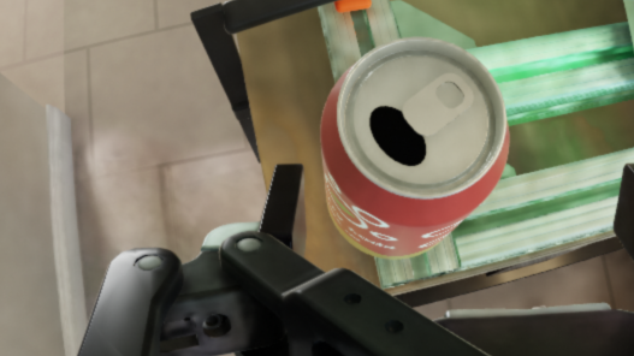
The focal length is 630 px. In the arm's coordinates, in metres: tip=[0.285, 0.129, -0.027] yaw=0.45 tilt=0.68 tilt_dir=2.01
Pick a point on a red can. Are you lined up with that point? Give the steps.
Red can: pixel (416, 147)
Spot straight below the gripper: (451, 189)
Error right in the picture: about -0.010 m
Error up in the picture: about 0.013 m
Picture right, in the arm's axes = (cos(yaw), sin(yaw)) = (cos(0.45), sin(0.45)) = (0.900, 0.435)
Picture up, in the arm's axes = (-sin(yaw), cos(yaw)) = (-0.435, 0.900)
Move = error right * picture right + error up * picture up = -0.010 * (0.900, 0.435) + 0.013 * (-0.435, 0.900) = (-0.015, 0.007) m
Target = tip + move = (0.285, 0.129) + (-0.015, 0.007) = (0.270, 0.136) m
Distance to move = sqrt((-0.015)^2 + 0.007^2) = 0.017 m
Lined up (within 0.02 m)? 0.017 < 0.02, so yes
